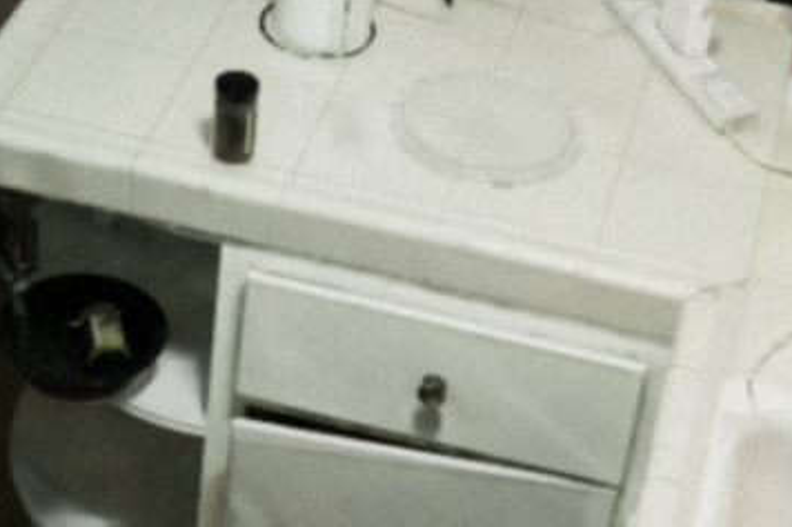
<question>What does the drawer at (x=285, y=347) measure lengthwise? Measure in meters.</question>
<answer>approximately 0.41 metres</answer>
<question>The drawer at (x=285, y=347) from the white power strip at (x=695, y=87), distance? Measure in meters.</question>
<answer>approximately 0.52 metres</answer>
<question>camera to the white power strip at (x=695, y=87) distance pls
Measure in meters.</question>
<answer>approximately 2.64 metres</answer>
